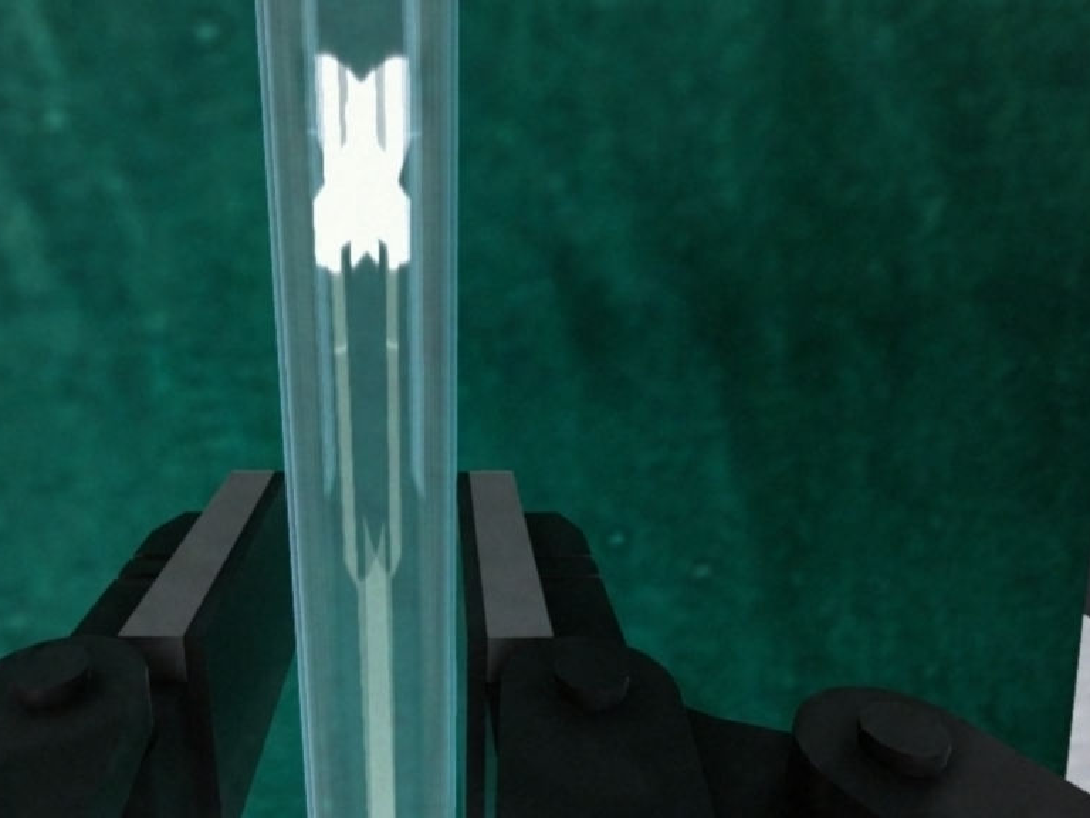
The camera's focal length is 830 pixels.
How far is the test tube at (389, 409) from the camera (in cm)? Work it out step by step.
Physical size ≈ 1.8 cm
Opposite edges: (281, 409), (457, 409)
Size in the image = 457 - 281 = 176 px
Depth = focal length · physical size / size in the image = 830 · 1.8 / 176 = 8.5 cm
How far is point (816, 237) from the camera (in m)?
0.169
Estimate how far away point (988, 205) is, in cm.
16.7
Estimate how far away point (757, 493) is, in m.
0.186
